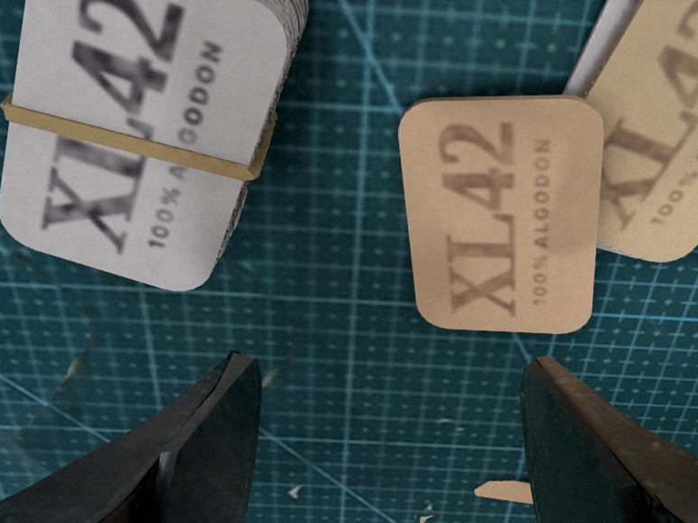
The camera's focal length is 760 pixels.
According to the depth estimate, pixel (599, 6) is 5.5 inches from the camera.
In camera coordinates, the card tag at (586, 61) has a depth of 5.6 inches.
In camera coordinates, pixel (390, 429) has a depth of 8.2 inches.
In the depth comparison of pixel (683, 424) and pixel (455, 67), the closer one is pixel (455, 67).
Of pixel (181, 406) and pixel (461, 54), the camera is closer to pixel (181, 406).
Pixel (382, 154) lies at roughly 6.2 inches from the camera.
